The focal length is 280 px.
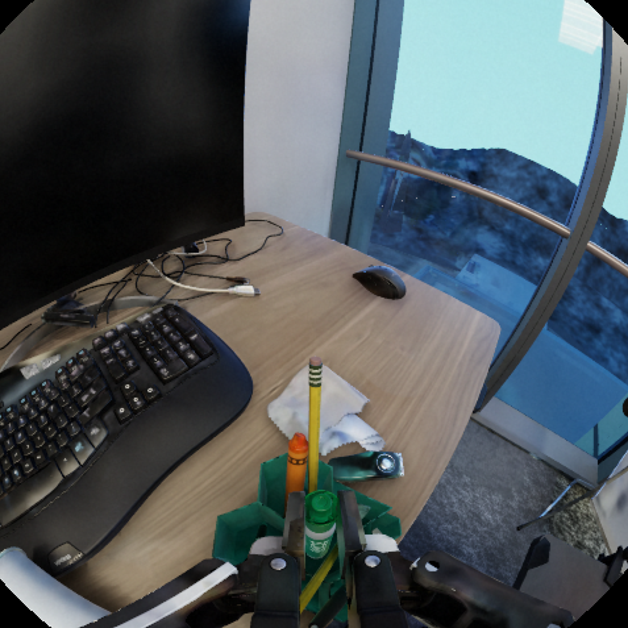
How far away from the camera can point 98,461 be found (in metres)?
0.197

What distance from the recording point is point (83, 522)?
0.487 ft

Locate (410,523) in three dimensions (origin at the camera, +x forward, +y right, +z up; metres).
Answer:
(0.217, 0.096, -0.208)

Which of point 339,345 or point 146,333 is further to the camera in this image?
point 339,345

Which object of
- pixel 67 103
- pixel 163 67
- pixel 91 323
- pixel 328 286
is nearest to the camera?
pixel 67 103

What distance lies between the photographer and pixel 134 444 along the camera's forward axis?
22.6 centimetres

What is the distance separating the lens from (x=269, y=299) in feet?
1.573

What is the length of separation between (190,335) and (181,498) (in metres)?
0.195

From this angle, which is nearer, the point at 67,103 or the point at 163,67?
the point at 67,103

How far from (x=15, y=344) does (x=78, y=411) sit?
30.7 centimetres

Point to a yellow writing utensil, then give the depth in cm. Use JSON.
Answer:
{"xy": [314, 427], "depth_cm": 17.3}

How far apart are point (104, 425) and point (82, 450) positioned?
0.127 feet

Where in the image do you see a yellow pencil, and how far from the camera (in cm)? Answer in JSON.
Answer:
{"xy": [329, 558], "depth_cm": 15.8}

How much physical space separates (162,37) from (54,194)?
24.6 cm

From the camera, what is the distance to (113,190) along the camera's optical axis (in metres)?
0.284

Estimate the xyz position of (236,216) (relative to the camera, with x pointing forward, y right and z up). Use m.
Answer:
(0.464, -0.136, 0.170)

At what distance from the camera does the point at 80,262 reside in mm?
291

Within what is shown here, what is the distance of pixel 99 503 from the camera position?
169 millimetres

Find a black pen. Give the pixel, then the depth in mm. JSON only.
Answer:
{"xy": [332, 608], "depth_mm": 97}

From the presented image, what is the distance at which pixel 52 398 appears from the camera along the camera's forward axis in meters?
0.214
